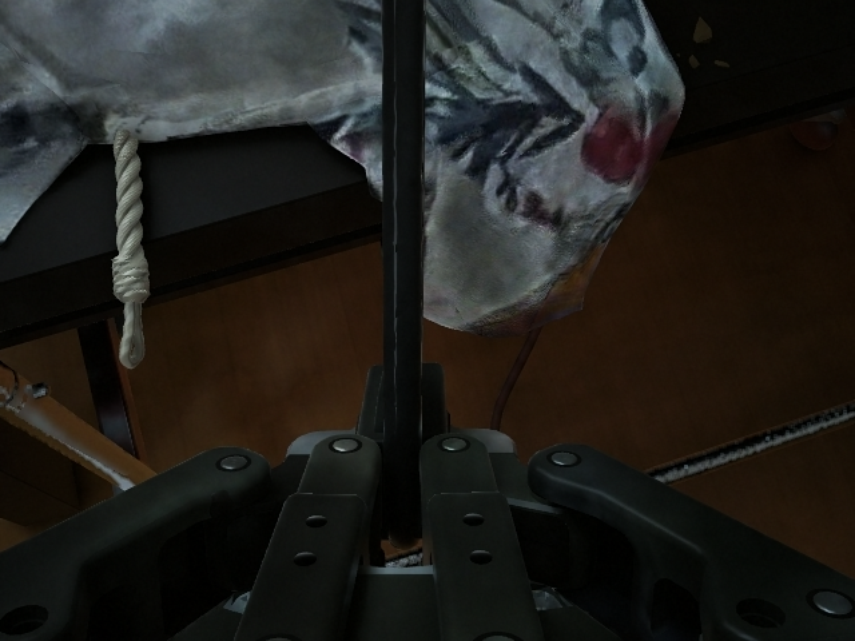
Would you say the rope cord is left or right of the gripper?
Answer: From what I can see, left.
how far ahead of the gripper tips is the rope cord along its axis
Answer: 20.9 cm.
